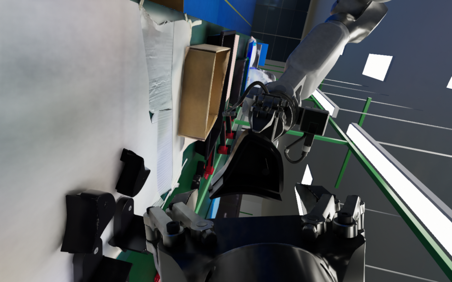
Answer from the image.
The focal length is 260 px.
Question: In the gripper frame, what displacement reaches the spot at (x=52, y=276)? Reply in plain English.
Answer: The fingertips will meet the spot at (x=52, y=276) after a gripper-frame move of 21.1cm left, 11.4cm down and 3.3cm forward.

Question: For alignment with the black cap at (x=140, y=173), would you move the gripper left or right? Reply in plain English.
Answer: Left, as far as I can tell.

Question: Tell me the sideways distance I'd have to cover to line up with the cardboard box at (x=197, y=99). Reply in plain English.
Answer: Probably 9.4cm left.

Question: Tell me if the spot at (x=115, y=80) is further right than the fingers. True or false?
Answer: False.

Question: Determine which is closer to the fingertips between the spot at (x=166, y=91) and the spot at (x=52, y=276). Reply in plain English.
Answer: The spot at (x=52, y=276) — that one's closer.

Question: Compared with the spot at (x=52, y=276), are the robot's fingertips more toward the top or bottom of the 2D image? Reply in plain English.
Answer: The robot's fingertips are closer to the top edge than the spot at (x=52, y=276).

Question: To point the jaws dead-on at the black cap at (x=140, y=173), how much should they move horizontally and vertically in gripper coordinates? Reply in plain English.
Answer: The in-plane displacement from the gripper axis to the black cap at (x=140, y=173) amounts to 15.0cm left and 2.7cm down.

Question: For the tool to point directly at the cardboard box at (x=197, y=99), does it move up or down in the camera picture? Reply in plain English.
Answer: It has to go up to point at the cardboard box at (x=197, y=99).

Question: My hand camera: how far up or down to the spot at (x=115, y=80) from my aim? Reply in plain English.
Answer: Shift 10.6cm up to line up.

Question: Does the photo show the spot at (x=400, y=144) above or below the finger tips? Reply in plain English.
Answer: The spot at (x=400, y=144) appears above the finger tips in the photo.

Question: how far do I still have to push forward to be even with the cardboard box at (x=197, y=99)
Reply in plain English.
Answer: 39.9cm.

